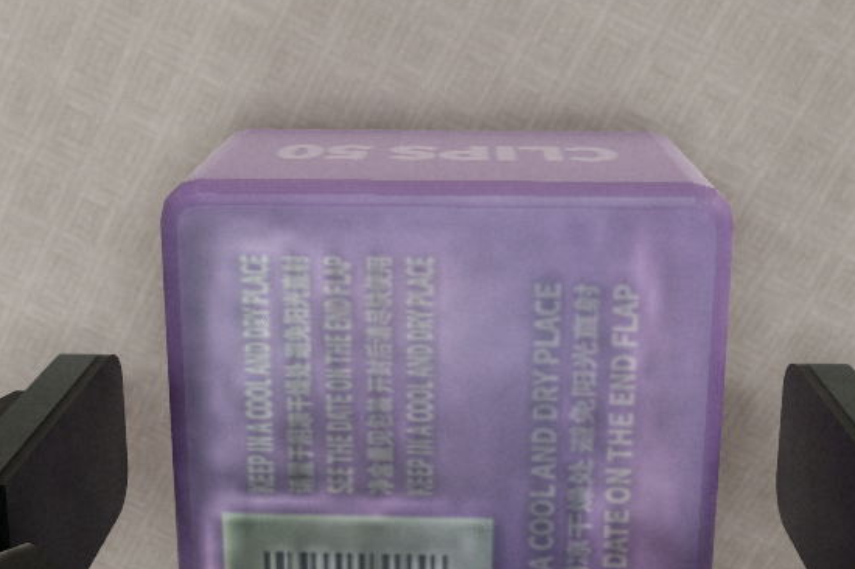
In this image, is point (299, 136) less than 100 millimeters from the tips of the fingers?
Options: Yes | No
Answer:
Yes
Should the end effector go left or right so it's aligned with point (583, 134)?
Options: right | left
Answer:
right
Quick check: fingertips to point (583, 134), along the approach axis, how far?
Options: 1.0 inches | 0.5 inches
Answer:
0.5 inches
